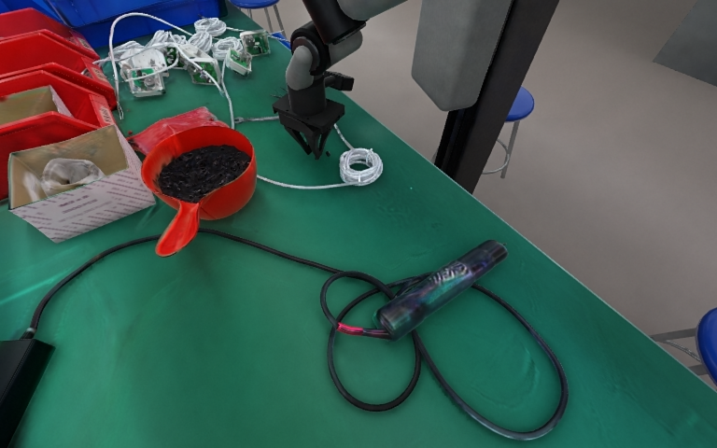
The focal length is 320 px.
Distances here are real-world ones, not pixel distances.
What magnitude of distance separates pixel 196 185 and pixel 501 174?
4.952 ft

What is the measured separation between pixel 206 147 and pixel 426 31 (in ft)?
1.585

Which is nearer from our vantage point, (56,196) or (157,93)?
(56,196)

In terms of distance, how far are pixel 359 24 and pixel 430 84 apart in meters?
0.359

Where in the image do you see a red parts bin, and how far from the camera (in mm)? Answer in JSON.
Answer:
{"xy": [22, 19], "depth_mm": 714}

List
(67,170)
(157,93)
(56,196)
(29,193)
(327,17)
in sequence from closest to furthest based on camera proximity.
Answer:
(327,17) → (56,196) → (29,193) → (67,170) → (157,93)

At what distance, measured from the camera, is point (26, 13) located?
712mm

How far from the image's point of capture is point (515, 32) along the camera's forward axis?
61.3 cm

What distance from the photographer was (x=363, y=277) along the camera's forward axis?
0.422 meters

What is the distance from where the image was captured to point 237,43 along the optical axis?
2.702ft

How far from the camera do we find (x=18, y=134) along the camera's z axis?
0.479m

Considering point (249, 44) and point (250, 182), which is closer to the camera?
point (250, 182)

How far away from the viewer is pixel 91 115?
2.070 ft

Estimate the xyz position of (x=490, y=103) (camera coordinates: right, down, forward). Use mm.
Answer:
(309, -282, 736)

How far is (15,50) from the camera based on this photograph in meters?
0.626

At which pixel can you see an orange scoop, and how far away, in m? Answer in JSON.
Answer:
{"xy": [175, 231], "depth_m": 0.349}

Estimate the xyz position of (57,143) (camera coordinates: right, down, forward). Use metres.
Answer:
(-0.472, -0.127, 0.494)

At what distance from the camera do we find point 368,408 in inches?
13.58

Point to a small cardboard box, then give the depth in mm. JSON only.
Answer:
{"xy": [101, 142], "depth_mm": 526}

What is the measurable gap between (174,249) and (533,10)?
0.721 m

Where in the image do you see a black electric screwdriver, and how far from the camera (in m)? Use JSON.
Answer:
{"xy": [389, 325], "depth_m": 0.365}
